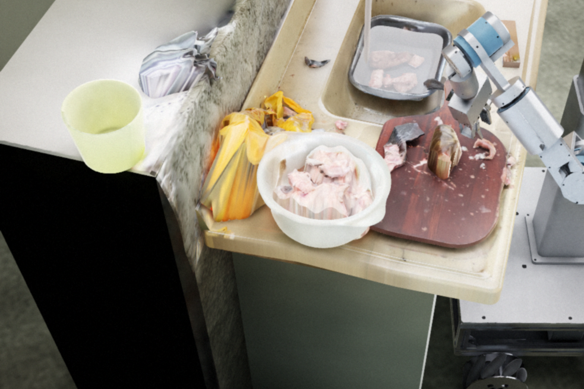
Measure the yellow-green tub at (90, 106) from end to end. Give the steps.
Physical size ~ 15.9 cm
Edge pixels: (88, 81), (131, 167)
Size in pixels = sqrt((131 - 88)**2 + (167 - 81)**2) = 96 px
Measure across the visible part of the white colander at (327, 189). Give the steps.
Physical size ~ 24.8 cm
Edge pixels: (258, 188), (389, 190)
Size in pixels = sqrt((389 - 258)**2 + (190 - 188)**2) = 131 px
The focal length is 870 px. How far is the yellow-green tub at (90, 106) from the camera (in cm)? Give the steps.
Depth = focal length * physical size / size in pixels = 870 * 15.9 / 96 = 144.1 cm
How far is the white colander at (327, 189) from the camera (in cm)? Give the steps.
Depth = focal length * physical size / size in pixels = 870 * 24.8 / 131 = 164.7 cm
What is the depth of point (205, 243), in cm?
174.5
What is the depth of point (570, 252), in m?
2.401
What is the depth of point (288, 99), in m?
1.945
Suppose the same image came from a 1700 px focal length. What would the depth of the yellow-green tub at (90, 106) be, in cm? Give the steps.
Depth = focal length * physical size / size in pixels = 1700 * 15.9 / 96 = 281.6 cm
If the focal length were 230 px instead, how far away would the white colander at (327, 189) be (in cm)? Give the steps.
Depth = focal length * physical size / size in pixels = 230 * 24.8 / 131 = 43.5 cm
